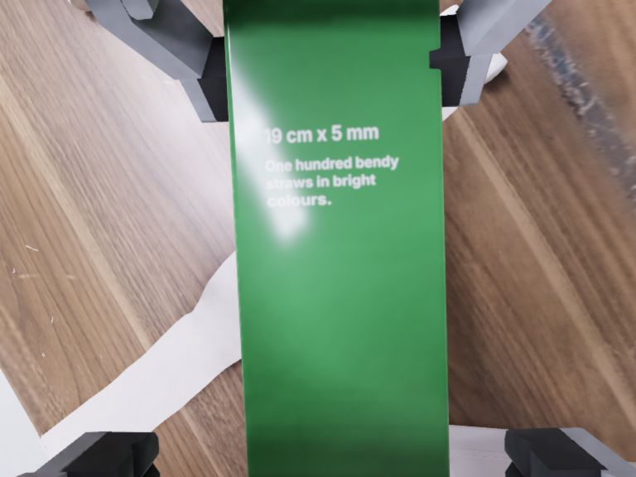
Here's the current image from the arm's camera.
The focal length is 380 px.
Looking through the camera, pixel (413, 459) is about ten centimetres away.
Between pixel (36, 101) and pixel (413, 459), the distance is thirty-four centimetres.
In this image, the depth of pixel (551, 464) is roughly seven centimetres.
Measured from the camera, pixel (134, 363) is twenty-nine centimetres away.
By my estimate, pixel (522, 189) is twenty-seven centimetres from the camera.
The segment joining pixel (243, 471) and pixel (522, 189) has a length of twenty-nine centimetres.
Measured from the camera, pixel (243, 471) is twenty-nine centimetres away.
